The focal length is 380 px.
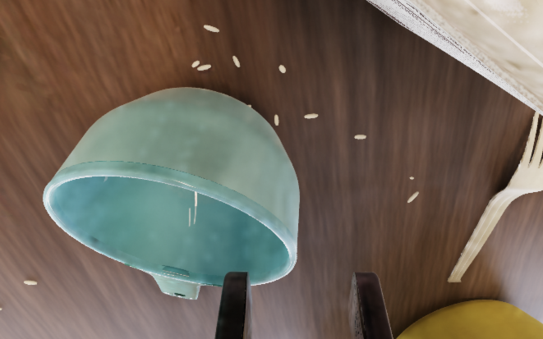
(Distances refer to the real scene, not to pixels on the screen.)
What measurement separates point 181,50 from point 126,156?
0.229 feet

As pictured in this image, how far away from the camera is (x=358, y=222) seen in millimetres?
236

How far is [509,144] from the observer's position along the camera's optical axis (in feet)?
0.71

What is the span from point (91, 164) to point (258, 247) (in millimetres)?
88

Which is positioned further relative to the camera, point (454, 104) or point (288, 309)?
point (288, 309)

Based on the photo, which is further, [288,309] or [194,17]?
[288,309]

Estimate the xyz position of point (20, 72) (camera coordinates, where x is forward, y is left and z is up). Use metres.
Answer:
(0.159, 0.102, 0.039)

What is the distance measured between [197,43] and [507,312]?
0.934 ft

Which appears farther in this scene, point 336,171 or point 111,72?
point 336,171

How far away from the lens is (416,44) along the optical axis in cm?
17.3

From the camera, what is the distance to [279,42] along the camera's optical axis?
165 millimetres

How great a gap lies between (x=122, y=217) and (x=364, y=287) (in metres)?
0.12

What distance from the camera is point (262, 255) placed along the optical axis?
0.17m

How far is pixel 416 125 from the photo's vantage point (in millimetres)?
200

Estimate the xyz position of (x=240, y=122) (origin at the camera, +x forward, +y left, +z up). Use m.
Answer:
(0.128, 0.010, 0.016)

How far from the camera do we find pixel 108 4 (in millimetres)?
148

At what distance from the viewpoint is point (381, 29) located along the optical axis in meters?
0.17
